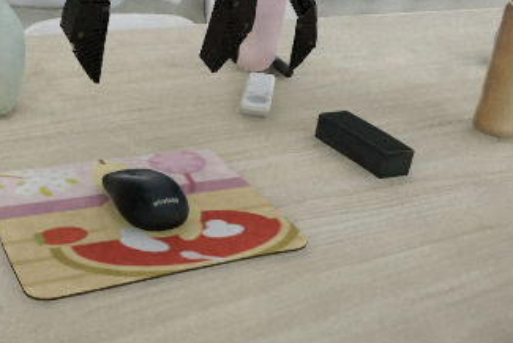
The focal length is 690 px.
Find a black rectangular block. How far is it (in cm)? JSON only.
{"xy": [384, 150], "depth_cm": 74.4}
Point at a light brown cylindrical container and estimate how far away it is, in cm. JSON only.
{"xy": [499, 117], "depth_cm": 88.4}
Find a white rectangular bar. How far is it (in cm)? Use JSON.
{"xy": [259, 82], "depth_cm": 96.4}
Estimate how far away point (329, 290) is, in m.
0.562
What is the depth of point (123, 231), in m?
0.607
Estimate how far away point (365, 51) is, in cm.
120.9
